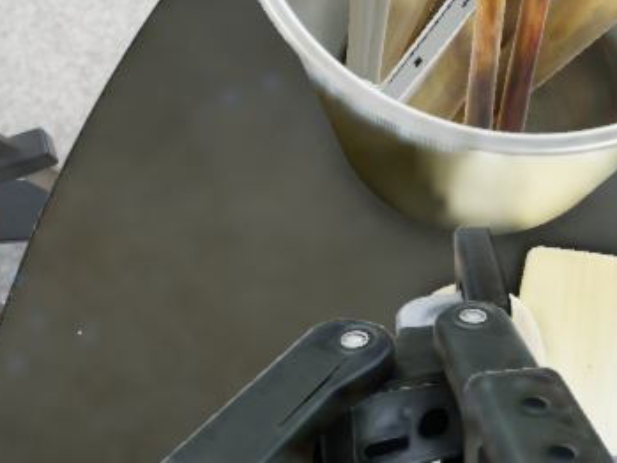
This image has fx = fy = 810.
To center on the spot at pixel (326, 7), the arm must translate left.
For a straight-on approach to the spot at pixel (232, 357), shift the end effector ten centimetres to the left and ten centimetres down.
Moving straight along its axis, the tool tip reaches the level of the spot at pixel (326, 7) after sixteen centimetres.
